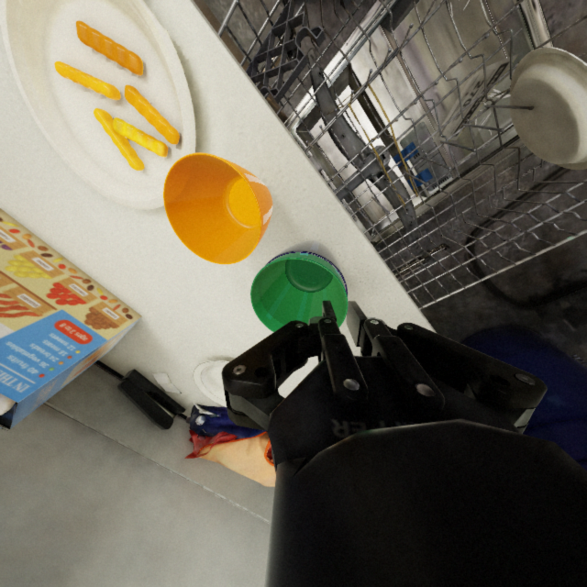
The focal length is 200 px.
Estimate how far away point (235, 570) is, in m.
0.47
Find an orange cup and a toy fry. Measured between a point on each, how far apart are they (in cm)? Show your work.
Orange cup: at (219, 234), depth ≈ 19.6 cm
Toy fry: at (121, 144), depth ≈ 19.6 cm
Offset across the image ≈ 13.3 cm
Depth offset = 19.6 - 19.6 = 0.0 cm
Straight-line distance = √(offset across the image² + depth offset²) = √(13.3² + 0.0²) = 13.3 cm
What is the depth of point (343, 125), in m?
0.41
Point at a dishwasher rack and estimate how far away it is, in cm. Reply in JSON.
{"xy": [354, 152], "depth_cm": 42.8}
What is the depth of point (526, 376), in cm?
7.8
